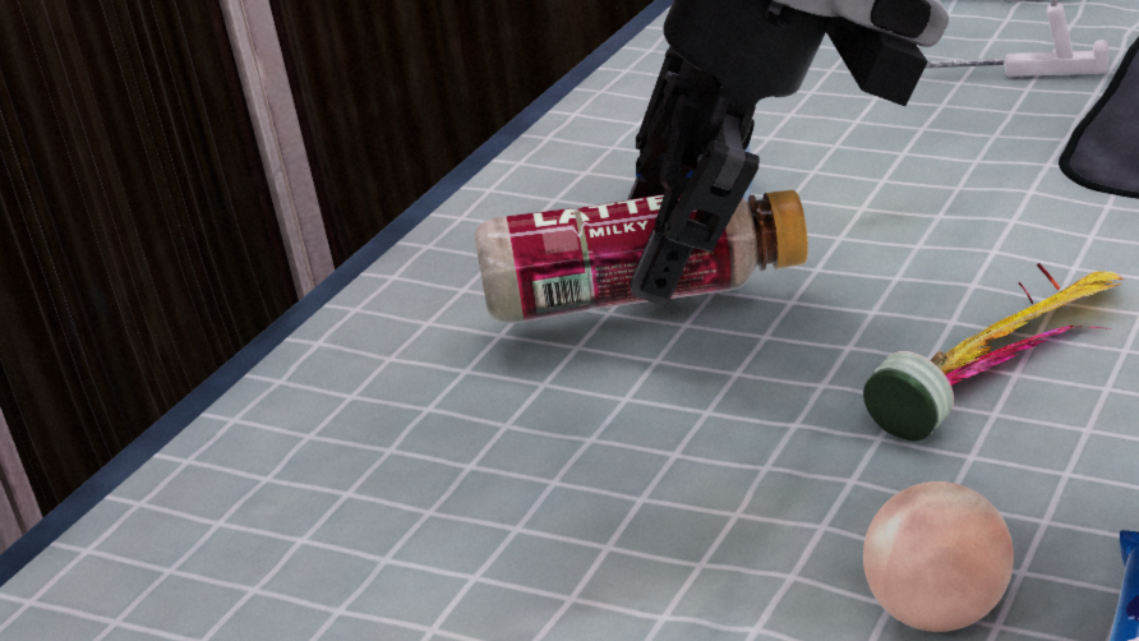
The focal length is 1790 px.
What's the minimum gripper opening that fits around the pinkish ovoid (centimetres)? 6.1cm
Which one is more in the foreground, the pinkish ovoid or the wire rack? the pinkish ovoid
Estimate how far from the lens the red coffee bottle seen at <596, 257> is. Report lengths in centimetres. 92.2cm
